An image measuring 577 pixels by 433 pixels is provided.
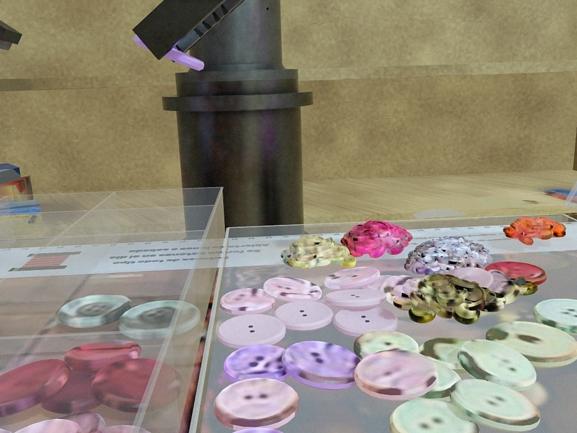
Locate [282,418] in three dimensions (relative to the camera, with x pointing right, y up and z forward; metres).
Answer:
(-0.002, -0.052, 0.146)

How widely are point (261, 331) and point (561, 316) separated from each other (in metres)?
0.106

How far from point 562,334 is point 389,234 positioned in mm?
108

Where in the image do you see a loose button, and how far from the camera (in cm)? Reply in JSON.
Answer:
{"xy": [499, 369], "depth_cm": 16.3}

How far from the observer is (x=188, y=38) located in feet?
0.674

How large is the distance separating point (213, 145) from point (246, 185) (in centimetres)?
5.3

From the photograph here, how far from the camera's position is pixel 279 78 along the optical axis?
1.892 feet

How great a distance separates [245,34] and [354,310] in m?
0.423

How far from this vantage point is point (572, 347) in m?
0.176

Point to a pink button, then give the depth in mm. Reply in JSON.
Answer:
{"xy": [370, 295], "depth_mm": 218}

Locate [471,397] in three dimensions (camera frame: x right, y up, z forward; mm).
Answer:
(48, -47, 147)

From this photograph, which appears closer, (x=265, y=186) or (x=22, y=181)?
(x=265, y=186)

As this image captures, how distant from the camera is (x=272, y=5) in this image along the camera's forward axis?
579 millimetres

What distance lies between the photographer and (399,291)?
0.200 meters

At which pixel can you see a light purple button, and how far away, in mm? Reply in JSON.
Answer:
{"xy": [191, 62], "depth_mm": 189}

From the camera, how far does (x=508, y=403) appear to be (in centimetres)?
14.7

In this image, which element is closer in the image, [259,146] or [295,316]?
[295,316]

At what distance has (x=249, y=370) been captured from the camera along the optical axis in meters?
0.170

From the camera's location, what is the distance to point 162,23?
0.177 m

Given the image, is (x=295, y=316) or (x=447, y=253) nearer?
(x=295, y=316)
